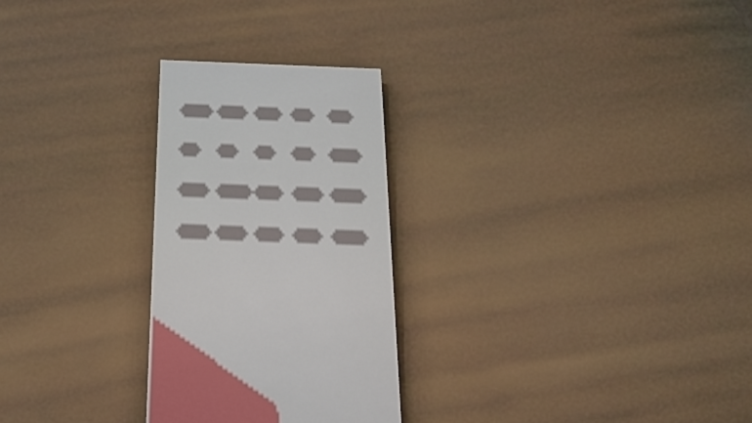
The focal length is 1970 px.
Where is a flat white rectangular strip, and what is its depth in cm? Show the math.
Position in the image: (254, 287)
Endpoints: (147, 399), (400, 405)
Size in pixels = sqrt((400 - 147)^2 + (405 - 399)^2) = 253 px
Real size ≈ 3.7 cm
Depth = focal length * real size / size in pixels = 1970 * 3.7 / 253 = 28.8 cm
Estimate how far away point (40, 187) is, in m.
0.317
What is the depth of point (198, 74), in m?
0.329
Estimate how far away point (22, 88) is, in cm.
33.1
